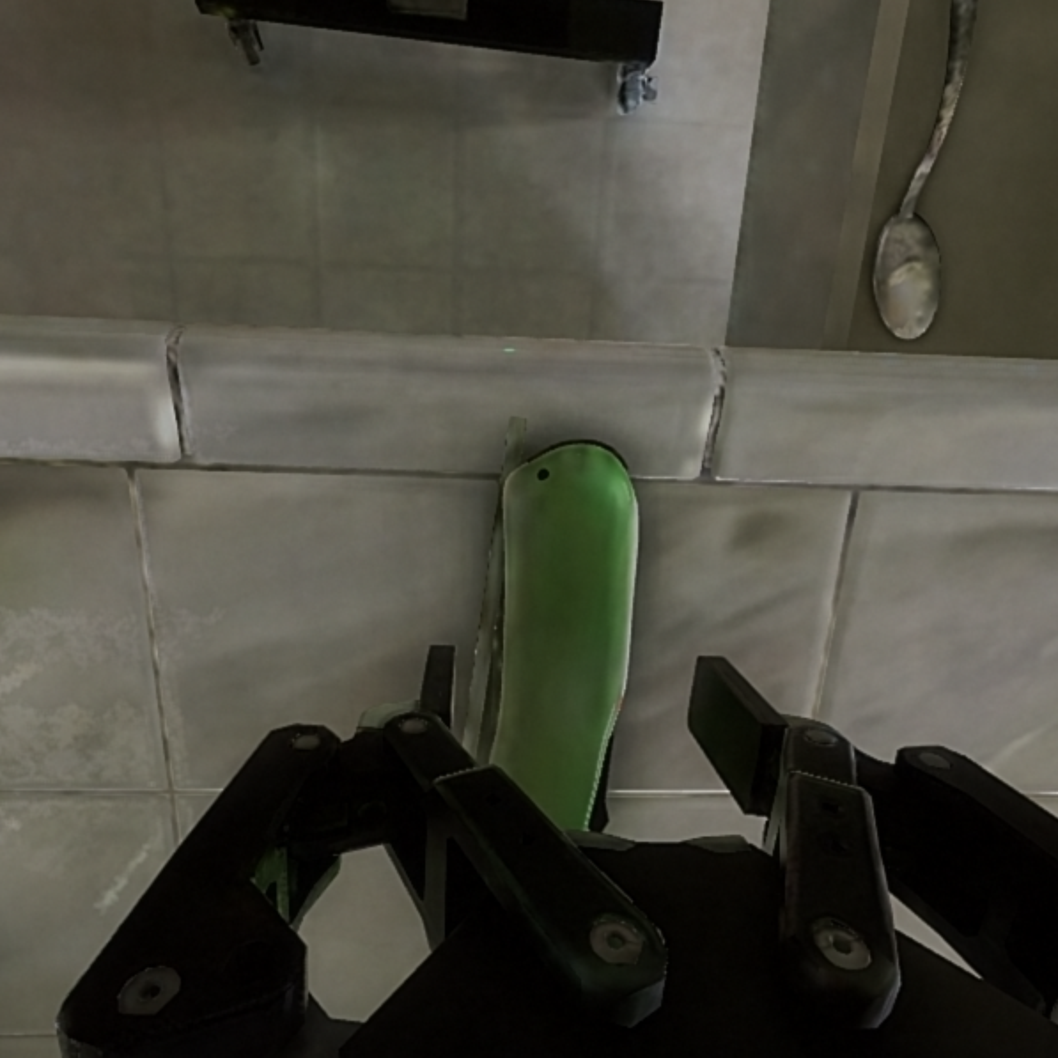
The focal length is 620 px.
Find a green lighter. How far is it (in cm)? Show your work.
Location: (548, 718)
Edge pixels: (503, 630), (630, 637)
Span in the image = sqrt((630 - 503)^2 + (637 - 630)^2) = 127 px
True span: about 3.8 cm
Depth = focal length * true span / span in the image = 620 * 3.8 / 127 = 18.6 cm
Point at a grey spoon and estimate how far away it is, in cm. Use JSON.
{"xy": [906, 289], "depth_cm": 35.0}
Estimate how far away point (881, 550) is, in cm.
20.1
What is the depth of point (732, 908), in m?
0.083
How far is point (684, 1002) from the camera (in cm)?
6.9
